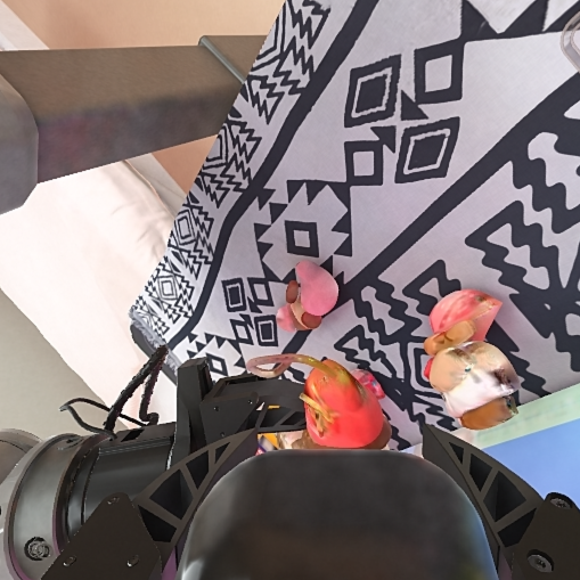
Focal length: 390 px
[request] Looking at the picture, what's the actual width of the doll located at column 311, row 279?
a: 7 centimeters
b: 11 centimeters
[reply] a
